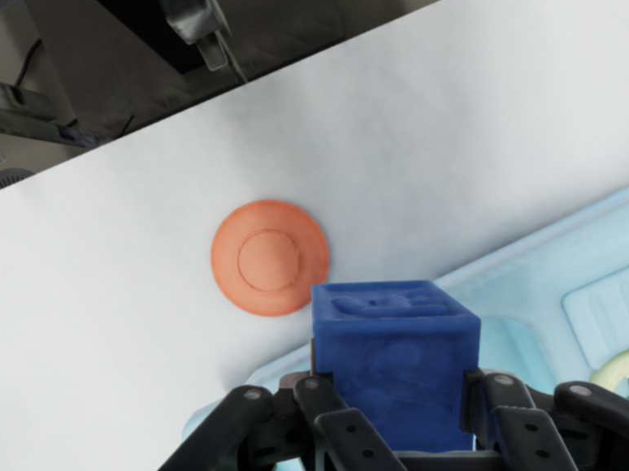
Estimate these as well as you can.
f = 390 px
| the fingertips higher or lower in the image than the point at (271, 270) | Lower. |
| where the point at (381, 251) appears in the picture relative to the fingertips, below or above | Above. |
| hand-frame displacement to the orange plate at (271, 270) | 5.7 centimeters left, 0.1 centimeters up, 14.7 centimeters forward. |
